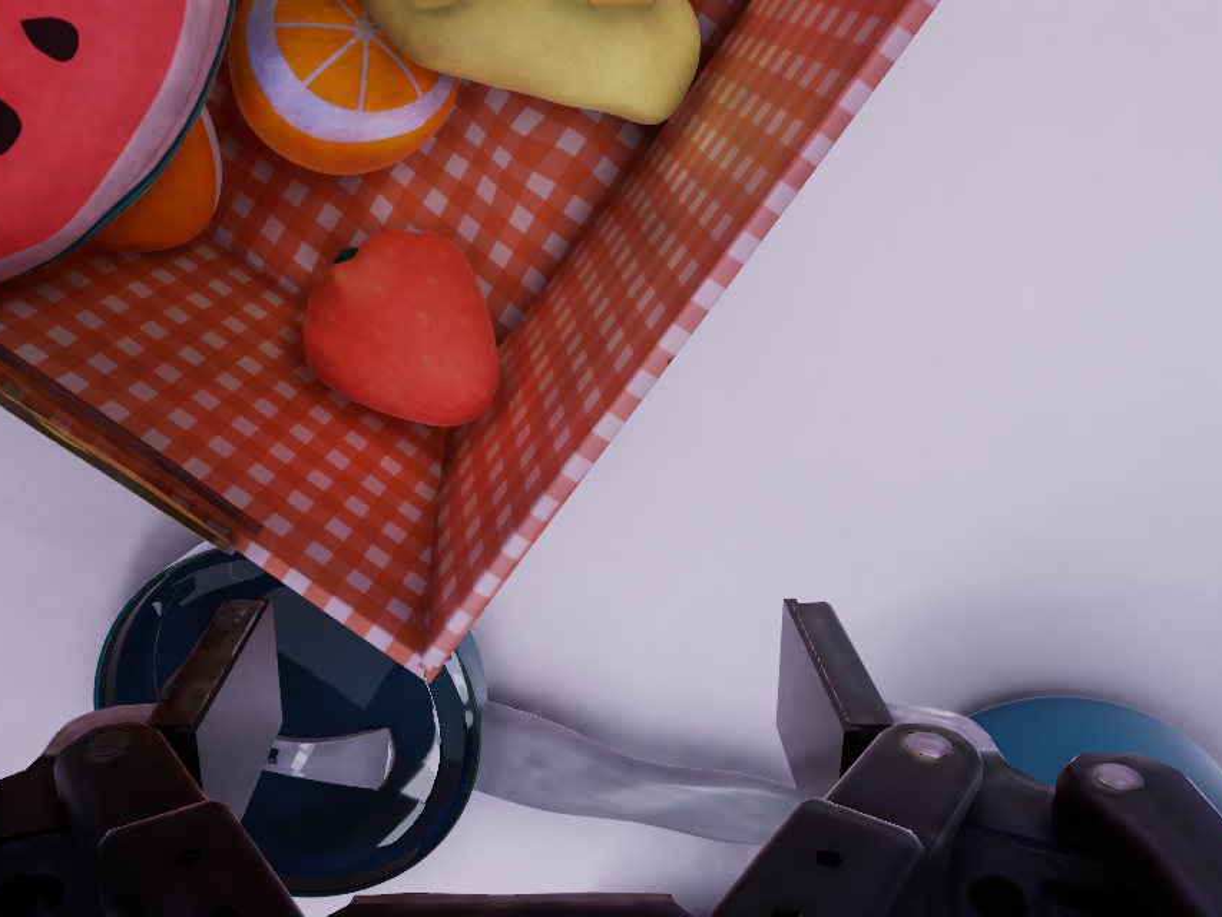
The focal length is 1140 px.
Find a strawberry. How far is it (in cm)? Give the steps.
Position in the image: (396, 338)
Opposite edges: (303, 327), (492, 327)
Apparent span = 492 - 303 = 189 px
Real span ~ 4.5 cm
Depth = focal length * real span / apparent span = 1140 * 4.5 / 189 = 27.1 cm
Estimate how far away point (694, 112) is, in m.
0.273
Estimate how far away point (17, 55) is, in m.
0.213
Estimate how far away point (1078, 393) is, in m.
0.307
